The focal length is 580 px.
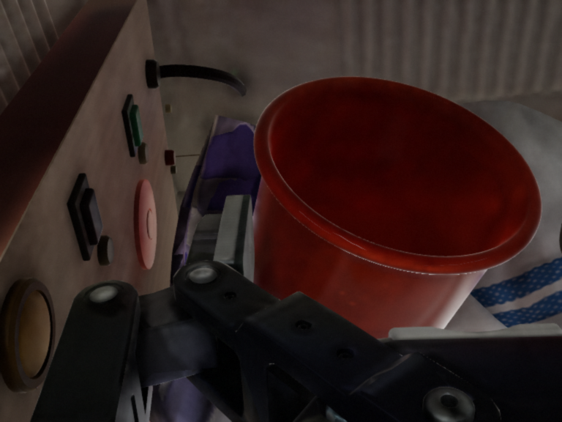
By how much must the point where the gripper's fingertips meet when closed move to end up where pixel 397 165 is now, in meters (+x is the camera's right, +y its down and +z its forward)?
(0.011, -0.015, 0.053)

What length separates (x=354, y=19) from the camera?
328 mm

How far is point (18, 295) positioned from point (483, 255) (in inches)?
4.37

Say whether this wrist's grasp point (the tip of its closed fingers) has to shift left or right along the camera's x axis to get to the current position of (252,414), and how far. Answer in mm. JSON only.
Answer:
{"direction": "left", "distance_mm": 40}

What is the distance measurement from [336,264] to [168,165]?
0.198 metres

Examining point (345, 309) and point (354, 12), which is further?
point (354, 12)

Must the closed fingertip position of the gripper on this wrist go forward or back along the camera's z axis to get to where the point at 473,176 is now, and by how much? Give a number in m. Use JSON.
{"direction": "forward", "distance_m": 0.031}

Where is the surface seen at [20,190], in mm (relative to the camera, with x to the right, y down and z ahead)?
(-61, -5, 135)

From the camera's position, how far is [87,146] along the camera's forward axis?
175mm

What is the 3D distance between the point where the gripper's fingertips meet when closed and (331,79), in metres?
0.055

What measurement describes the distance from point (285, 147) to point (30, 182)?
0.090 m

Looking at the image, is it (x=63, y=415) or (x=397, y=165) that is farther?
(x=397, y=165)

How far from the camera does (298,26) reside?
33.1 centimetres

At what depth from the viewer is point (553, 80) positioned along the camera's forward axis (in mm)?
346

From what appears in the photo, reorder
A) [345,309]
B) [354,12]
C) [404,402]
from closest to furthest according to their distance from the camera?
[404,402]
[345,309]
[354,12]

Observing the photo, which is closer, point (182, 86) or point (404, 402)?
point (404, 402)

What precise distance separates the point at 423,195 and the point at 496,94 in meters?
0.162

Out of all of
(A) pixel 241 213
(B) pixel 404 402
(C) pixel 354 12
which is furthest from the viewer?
(C) pixel 354 12

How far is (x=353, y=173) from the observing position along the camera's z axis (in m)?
0.231

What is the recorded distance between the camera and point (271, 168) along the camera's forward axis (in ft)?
0.523

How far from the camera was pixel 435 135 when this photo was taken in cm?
20.9

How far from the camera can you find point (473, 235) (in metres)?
0.203

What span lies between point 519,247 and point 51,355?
121mm

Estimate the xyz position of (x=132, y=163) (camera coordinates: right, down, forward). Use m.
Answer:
(-0.061, -0.020, 0.238)

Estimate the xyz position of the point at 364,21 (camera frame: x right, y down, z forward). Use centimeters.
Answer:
(4.8, -10.7, 32.7)

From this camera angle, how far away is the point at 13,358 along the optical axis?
4.42 inches
